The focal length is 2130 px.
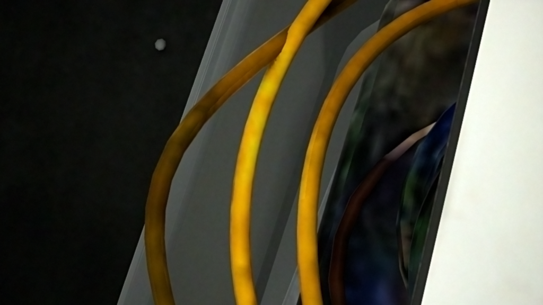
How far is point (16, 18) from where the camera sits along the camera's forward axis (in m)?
1.318

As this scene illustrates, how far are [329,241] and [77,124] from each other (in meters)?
0.615

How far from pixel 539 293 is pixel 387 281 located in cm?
33.6

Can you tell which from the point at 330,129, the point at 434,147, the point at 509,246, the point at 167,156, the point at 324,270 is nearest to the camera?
the point at 509,246

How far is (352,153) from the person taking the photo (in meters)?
0.709

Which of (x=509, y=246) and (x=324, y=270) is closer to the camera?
(x=509, y=246)

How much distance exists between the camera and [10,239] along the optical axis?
127.1 cm

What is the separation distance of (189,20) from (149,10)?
2.6 centimetres

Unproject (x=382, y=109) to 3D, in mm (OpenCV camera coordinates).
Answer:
(37, -14, 710)

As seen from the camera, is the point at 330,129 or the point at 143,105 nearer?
the point at 330,129

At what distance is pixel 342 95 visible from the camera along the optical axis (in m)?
0.603

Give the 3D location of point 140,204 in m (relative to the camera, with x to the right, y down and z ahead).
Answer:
(-0.078, 0.031, 1.279)

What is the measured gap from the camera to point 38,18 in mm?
1318

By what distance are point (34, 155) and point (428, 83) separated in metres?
0.609

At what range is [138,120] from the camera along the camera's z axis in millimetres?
1297

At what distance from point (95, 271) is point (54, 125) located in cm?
9.6

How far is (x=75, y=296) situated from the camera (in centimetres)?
126.0

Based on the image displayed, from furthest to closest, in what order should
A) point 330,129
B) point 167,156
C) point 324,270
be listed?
point 324,270 > point 330,129 > point 167,156

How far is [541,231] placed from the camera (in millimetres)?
357

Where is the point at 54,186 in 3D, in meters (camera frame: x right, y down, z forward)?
(-0.130, 0.020, 1.282)

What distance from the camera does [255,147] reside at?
573 mm

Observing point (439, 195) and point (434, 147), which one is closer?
point (439, 195)

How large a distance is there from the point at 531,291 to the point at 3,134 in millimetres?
962
